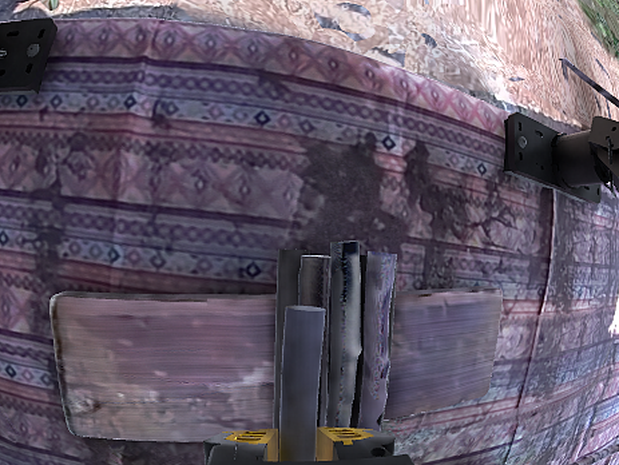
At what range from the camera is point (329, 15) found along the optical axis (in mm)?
1113

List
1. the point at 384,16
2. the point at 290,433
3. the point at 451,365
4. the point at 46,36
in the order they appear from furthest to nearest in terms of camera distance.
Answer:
the point at 384,16, the point at 451,365, the point at 46,36, the point at 290,433

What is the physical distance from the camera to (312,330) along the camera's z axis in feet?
0.537

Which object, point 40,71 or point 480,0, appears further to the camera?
point 480,0

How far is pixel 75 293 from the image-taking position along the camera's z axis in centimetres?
23.1

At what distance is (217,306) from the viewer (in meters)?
0.249

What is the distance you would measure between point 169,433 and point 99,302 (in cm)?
12.0

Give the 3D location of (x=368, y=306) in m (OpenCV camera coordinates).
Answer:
(0.042, 0.053, 0.244)

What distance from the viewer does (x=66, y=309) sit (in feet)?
0.715

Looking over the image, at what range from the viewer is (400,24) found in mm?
1186

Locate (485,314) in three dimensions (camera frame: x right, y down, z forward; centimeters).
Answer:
(17.7, 8.0, 31.2)

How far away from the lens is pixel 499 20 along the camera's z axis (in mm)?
1338

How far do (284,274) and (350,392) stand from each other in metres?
0.098

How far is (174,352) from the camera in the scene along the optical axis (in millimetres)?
239

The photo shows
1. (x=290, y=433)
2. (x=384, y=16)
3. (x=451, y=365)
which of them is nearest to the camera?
(x=290, y=433)

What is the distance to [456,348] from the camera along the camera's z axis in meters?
0.302

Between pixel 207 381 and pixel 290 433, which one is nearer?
pixel 290 433

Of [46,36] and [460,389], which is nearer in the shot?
[46,36]

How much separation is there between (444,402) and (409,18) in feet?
4.586

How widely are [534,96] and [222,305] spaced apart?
5.718 ft

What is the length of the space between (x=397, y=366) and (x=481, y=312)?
0.104 metres

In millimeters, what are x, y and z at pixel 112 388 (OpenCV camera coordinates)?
(-153, 122, 224)

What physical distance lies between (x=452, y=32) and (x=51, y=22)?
4.917 ft
